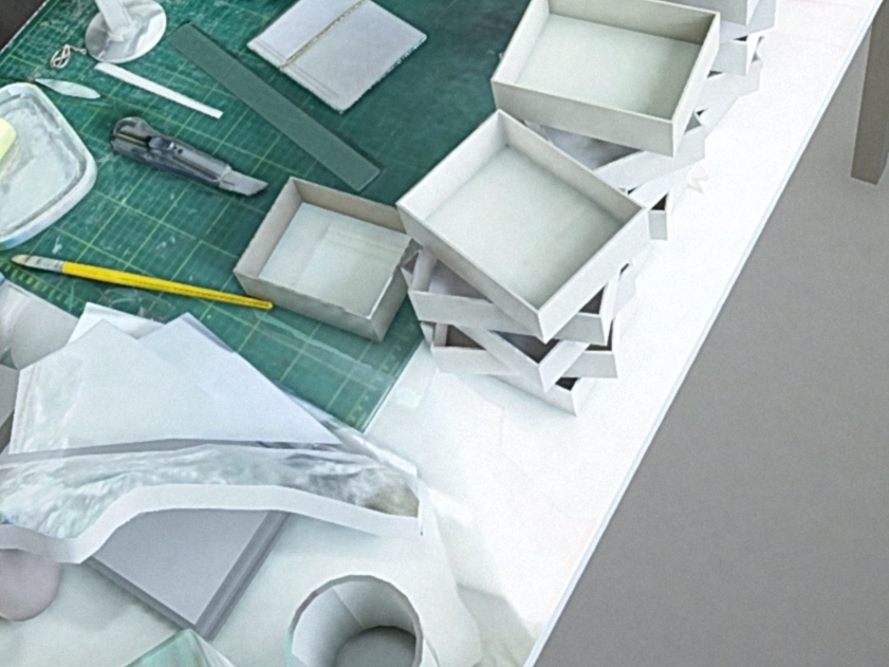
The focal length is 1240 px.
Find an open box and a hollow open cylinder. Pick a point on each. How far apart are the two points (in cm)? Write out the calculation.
Open box: at (338, 260), depth ≈ 107.7 cm
Hollow open cylinder: at (369, 661), depth ≈ 87.8 cm
Offset across the image ≈ 27.2 cm
Depth offset = 107.7 - 87.8 = 19.9 cm
Distance = √(offset across the image² + depth offset²) = √(27.2² + 19.9²) = 33.7 cm
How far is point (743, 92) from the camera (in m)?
1.03
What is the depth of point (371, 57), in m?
1.20
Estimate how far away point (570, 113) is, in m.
0.88
